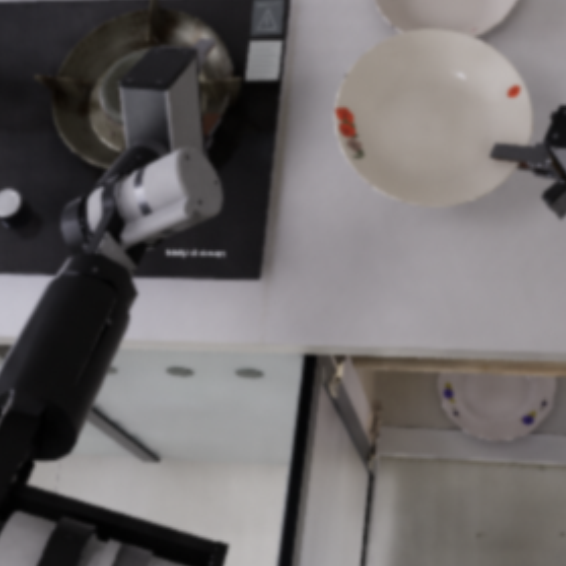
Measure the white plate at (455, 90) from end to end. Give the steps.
Real size: about 20.3 cm
Edge pixels: (335, 117), (533, 117)
Size in the image = 533 - 335 = 198 px
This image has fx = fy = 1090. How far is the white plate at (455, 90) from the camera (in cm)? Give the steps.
Depth = focal length * real size / size in the image = 1090 * 20.3 / 198 = 111.8 cm
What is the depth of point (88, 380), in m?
0.68
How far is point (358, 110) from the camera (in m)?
1.15
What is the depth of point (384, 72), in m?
1.16
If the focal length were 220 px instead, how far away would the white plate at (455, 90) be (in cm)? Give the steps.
Depth = focal length * real size / size in the image = 220 * 20.3 / 198 = 22.6 cm
